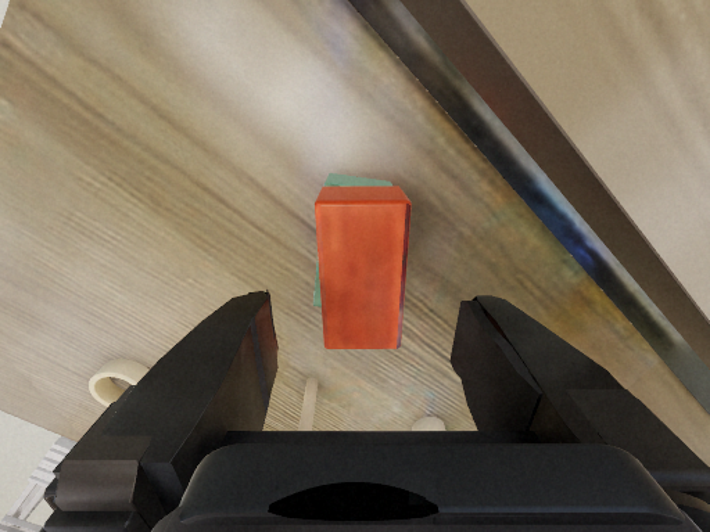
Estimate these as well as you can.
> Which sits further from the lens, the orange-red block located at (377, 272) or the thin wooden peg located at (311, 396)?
The thin wooden peg.
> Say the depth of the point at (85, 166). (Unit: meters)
0.171 m.
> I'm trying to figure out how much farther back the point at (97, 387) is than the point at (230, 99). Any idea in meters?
0.071 m.
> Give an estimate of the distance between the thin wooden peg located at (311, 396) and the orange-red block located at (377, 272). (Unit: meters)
0.161 m.
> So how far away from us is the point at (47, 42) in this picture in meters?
0.146 m.
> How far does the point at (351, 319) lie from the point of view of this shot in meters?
0.112 m.
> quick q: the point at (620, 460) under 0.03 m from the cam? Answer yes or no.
Yes.
